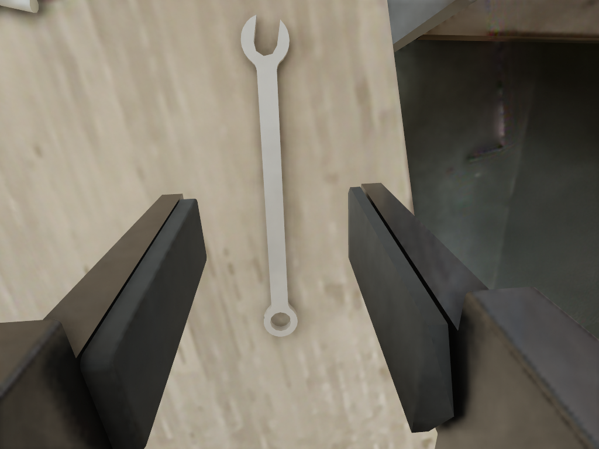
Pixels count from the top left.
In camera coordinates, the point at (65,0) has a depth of 0.126 m.
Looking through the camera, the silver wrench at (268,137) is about 0.137 m away.
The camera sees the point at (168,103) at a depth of 0.136 m.
